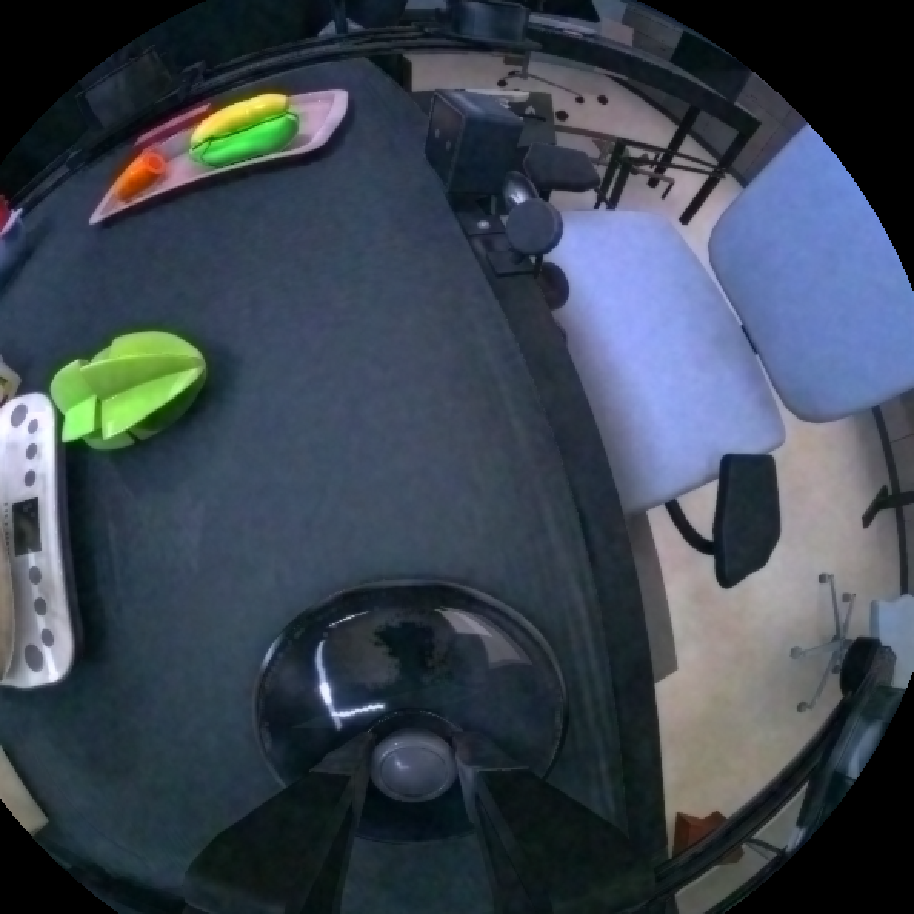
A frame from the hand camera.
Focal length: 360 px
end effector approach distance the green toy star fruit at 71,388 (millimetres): 16
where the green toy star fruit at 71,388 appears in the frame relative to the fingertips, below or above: above
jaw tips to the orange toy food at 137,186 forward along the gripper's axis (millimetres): 115
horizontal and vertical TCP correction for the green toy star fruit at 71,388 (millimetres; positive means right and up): (-137, 120)
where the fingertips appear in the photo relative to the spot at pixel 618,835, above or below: above
